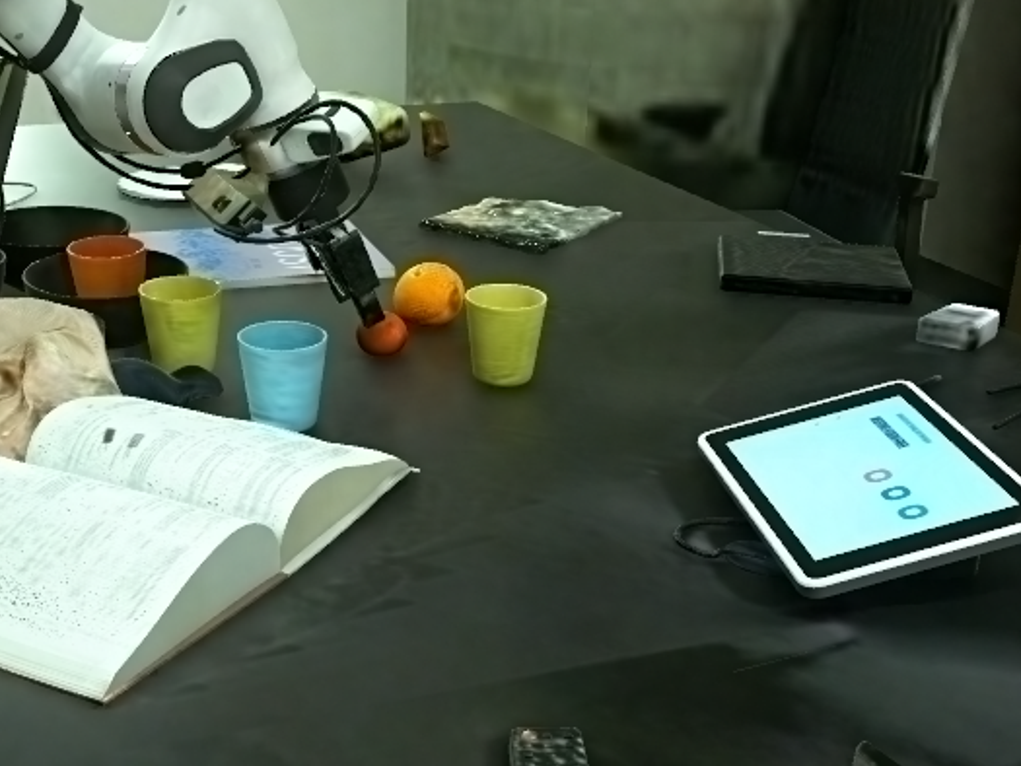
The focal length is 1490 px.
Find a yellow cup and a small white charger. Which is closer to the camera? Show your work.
Yellow cup: at (185, 313), depth ≈ 137.3 cm
Small white charger: at (959, 329), depth ≈ 155.8 cm
Compare the depths: 137.3 < 155.8
Closer: yellow cup
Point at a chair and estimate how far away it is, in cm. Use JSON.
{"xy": [911, 80], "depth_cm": 275.2}
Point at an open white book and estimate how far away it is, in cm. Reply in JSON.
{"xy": [125, 595], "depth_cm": 96.9}
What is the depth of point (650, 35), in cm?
296.2
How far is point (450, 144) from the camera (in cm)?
229.5
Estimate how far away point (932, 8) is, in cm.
270.6
